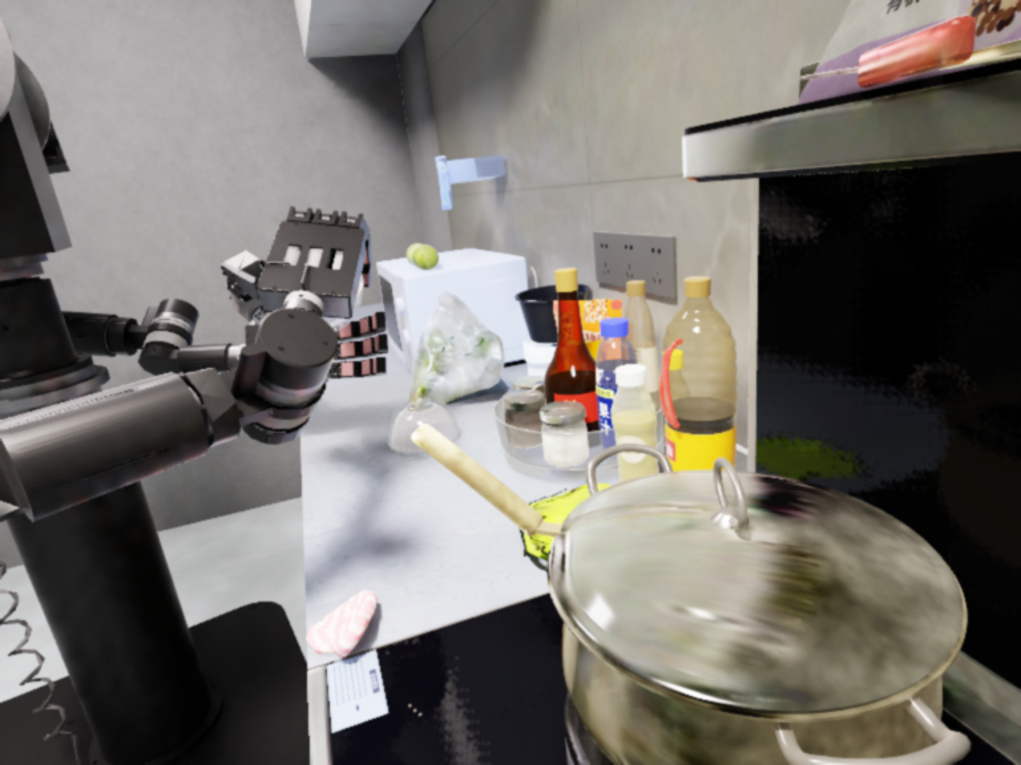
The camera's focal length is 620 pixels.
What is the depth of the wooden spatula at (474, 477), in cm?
46.6
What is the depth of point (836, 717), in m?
0.289
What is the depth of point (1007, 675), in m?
0.456
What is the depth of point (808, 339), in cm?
57.3
